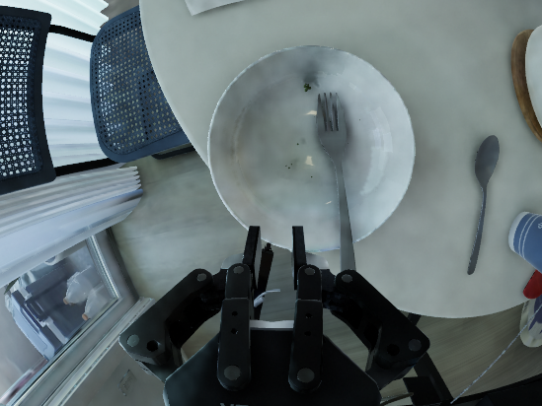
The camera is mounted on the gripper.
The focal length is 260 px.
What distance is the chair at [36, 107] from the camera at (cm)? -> 39.4
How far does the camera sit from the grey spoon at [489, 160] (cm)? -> 23.0
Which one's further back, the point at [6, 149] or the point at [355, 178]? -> point at [6, 149]
